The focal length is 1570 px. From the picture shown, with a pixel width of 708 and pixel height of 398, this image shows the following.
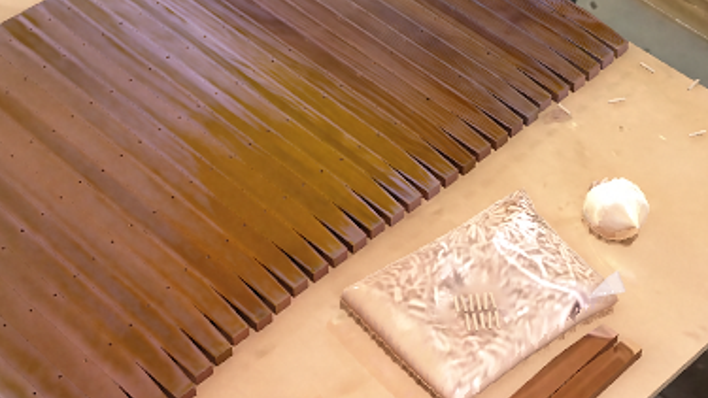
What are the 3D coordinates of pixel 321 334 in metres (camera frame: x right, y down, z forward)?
(-0.047, 0.201, 2.315)

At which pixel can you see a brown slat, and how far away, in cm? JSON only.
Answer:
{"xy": [367, 134], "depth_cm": 256.7}

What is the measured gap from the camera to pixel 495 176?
252.8 cm

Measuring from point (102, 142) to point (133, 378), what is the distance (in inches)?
19.10

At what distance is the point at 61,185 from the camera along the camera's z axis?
2.50m

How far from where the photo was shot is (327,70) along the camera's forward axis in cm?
267.5

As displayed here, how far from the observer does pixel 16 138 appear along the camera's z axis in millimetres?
2578

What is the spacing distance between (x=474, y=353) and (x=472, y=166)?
0.41m

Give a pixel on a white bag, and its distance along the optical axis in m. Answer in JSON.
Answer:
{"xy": [625, 199], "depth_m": 2.371}

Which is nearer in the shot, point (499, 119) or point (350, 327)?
point (350, 327)

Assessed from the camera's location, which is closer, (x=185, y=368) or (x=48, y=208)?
(x=185, y=368)

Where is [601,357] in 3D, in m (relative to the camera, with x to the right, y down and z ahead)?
(0.357, 0.229, 2.244)

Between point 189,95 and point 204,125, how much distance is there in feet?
0.26

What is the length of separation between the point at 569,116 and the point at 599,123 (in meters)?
0.05

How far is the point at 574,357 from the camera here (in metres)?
2.25

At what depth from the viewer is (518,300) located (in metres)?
2.29

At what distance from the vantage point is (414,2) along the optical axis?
109.92 inches

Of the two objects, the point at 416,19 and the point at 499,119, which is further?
the point at 416,19

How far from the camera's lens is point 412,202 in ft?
8.09
